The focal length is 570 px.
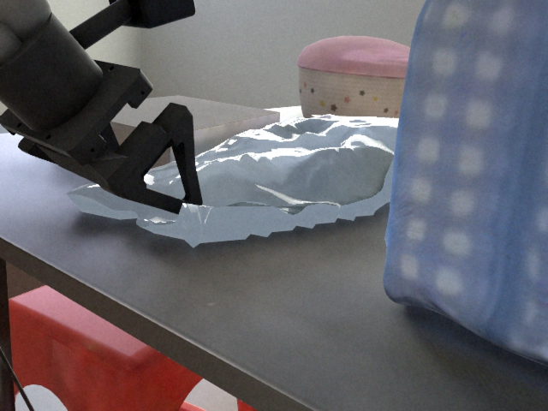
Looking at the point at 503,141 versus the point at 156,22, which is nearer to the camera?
the point at 503,141

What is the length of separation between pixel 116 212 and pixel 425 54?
23.6cm

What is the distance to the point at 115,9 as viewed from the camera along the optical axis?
0.357 m

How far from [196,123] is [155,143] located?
0.743 feet

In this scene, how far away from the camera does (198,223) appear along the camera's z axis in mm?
362

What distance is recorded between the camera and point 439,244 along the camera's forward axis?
0.264m

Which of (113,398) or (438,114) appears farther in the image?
(113,398)

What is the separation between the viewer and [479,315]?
264mm

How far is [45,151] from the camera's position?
0.349m

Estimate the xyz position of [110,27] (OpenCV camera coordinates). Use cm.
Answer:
(-10.2, -11.1, 35.6)

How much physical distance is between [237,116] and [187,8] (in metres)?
0.240

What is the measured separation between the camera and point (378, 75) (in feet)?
2.712

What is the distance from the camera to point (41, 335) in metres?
0.752

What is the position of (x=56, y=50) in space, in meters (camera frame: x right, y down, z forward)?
(-0.120, -0.085, 0.315)

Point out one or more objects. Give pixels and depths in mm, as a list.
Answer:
- round pink-topped container [330,60]: 841 mm

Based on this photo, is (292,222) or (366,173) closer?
(292,222)

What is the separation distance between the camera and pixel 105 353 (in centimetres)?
69.6

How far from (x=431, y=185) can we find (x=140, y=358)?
52.6cm
